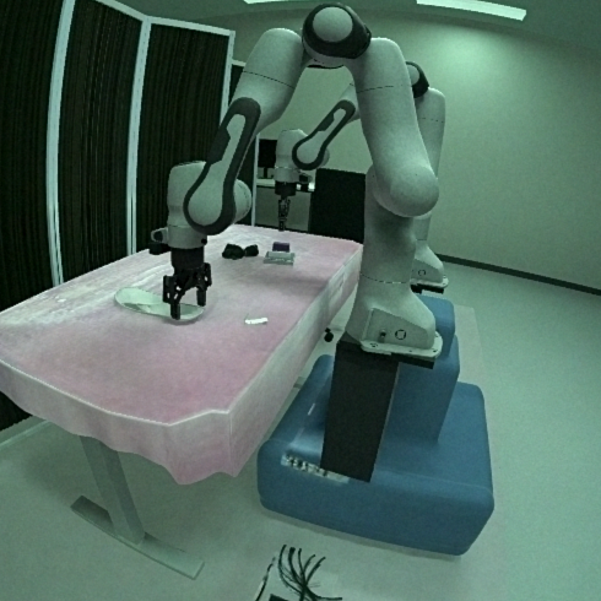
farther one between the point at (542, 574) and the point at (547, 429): The point at (547, 429)
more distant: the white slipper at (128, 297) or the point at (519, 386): The point at (519, 386)
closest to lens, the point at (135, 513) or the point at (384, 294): The point at (384, 294)
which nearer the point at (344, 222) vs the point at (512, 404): The point at (512, 404)
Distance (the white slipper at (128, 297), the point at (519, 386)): 2.09 m
